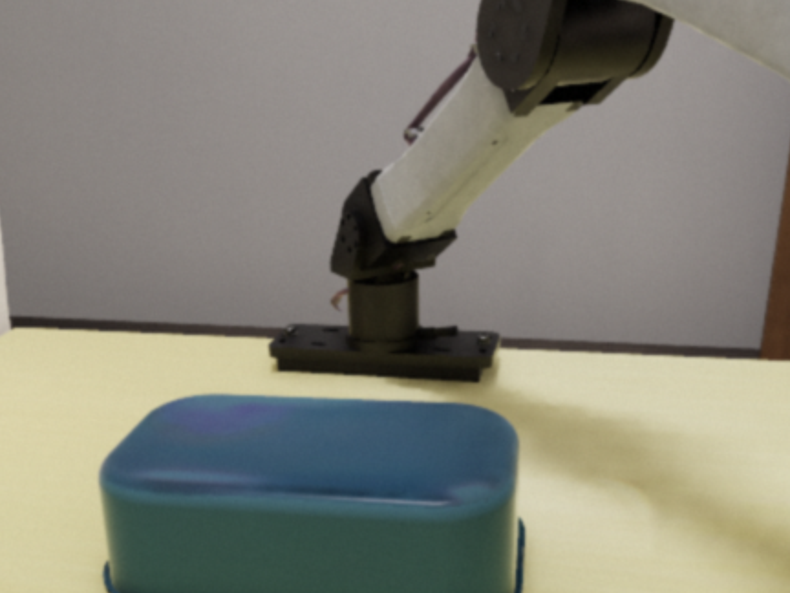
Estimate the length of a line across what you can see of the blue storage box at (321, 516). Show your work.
Actual span ≈ 21.9 cm
Edges: (102, 508), (522, 524)
Span in pixels = √((522 − 102)² + (524 − 508)²) = 420 px
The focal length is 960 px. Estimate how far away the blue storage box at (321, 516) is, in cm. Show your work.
Depth = focal length × actual span ÷ span in pixels = 960 × 21.9 ÷ 420 = 50.1 cm
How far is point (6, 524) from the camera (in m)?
0.62
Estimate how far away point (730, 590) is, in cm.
51.5
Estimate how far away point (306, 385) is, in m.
0.82
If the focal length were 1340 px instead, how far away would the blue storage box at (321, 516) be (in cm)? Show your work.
Depth = focal length × actual span ÷ span in pixels = 1340 × 21.9 ÷ 420 = 69.9 cm
